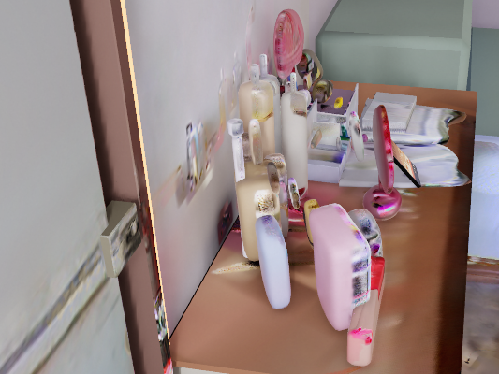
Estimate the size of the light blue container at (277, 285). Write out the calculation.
Real size ~ 18.0 cm
Edges: (267, 215), (280, 308)
Size in the image = sqrt((280 - 267)**2 + (308 - 215)**2) = 94 px
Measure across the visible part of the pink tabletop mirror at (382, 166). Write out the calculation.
Real size ~ 27.0 cm
Edges: (382, 104), (382, 220)
Size in the image = 220 - 104 = 116 px
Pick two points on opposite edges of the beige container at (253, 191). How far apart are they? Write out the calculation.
Real size ~ 8.7 cm
Edges: (235, 190), (279, 185)
Size in the image = sqrt((279 - 235)**2 + (190 - 185)**2) = 44 px
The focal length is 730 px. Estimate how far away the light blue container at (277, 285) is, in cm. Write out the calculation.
Distance = focal length * real size / size in the image = 730 * 18.0 / 94 = 139.8 cm
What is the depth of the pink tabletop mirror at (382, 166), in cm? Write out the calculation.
Distance = focal length * real size / size in the image = 730 * 27.0 / 116 = 169.9 cm
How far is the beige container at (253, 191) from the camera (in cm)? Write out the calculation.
Distance = focal length * real size / size in the image = 730 * 8.7 / 44 = 144.3 cm
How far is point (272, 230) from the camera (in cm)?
134.0
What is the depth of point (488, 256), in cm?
242.4
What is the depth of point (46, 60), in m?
0.789
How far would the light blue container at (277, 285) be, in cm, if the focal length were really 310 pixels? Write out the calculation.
Distance = focal length * real size / size in the image = 310 * 18.0 / 94 = 59.4 cm
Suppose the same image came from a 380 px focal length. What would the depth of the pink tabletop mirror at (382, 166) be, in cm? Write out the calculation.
Distance = focal length * real size / size in the image = 380 * 27.0 / 116 = 88.4 cm
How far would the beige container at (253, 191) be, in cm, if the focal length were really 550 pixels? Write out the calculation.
Distance = focal length * real size / size in the image = 550 * 8.7 / 44 = 108.8 cm
